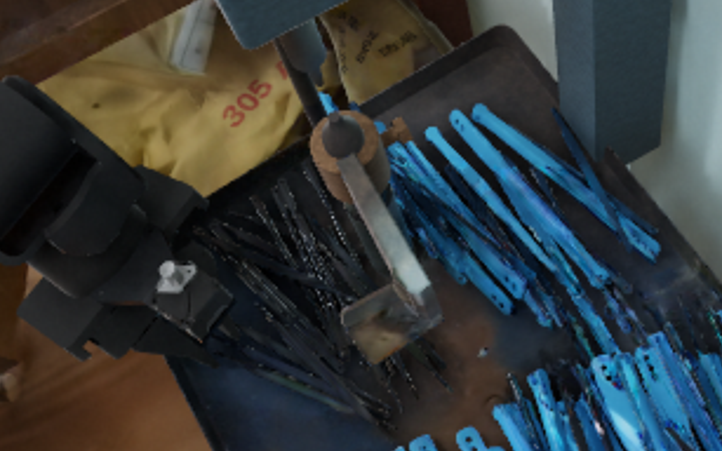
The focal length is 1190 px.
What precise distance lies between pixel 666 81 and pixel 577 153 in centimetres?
6.8

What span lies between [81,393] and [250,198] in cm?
77.5

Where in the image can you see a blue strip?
[704,428]

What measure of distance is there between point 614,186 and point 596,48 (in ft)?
0.432

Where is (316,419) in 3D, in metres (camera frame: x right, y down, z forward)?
(-0.025, 0.108, 0.678)

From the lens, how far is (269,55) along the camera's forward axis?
3.540 ft

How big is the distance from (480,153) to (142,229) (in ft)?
0.701

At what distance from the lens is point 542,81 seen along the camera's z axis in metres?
0.733

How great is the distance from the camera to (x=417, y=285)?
1.747 ft

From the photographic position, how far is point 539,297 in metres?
0.663

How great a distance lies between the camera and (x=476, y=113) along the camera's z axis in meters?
0.721

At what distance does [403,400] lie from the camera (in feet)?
2.206

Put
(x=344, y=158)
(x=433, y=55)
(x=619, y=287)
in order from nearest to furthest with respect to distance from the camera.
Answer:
(x=344, y=158) → (x=619, y=287) → (x=433, y=55)

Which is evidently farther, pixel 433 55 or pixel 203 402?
pixel 433 55

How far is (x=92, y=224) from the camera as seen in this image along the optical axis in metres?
0.583

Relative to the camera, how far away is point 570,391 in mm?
656

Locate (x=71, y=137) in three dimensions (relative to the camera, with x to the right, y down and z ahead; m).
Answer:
(-0.138, -0.042, 0.577)

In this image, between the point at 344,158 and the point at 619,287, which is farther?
the point at 619,287
